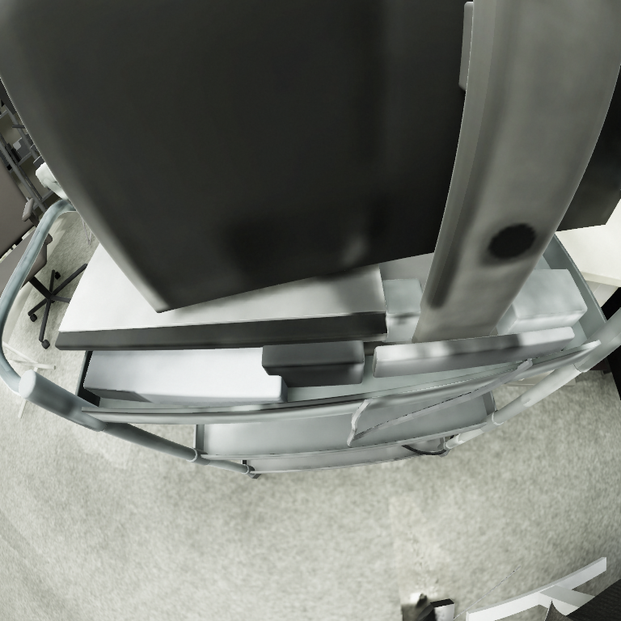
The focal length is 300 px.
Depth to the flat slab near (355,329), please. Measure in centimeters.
25.3 cm
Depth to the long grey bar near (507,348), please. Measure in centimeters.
24.5 cm
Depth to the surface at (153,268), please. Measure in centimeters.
21.4 cm
